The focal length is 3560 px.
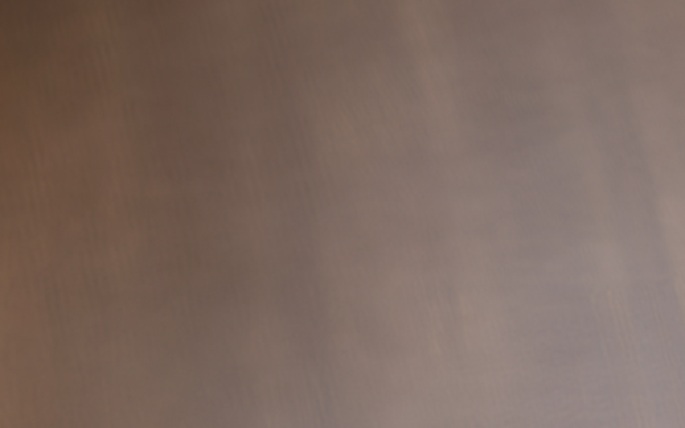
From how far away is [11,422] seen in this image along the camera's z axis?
121.2cm

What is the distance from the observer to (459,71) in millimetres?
1286

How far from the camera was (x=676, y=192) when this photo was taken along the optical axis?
1211 millimetres

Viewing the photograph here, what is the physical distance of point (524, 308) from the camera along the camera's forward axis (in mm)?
1189

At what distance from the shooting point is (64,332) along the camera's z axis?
4.064 ft

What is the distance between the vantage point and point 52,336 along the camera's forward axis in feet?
4.064

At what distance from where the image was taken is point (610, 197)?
1218 mm

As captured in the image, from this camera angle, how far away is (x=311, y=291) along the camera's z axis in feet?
4.008

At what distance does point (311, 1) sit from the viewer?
133.8 centimetres
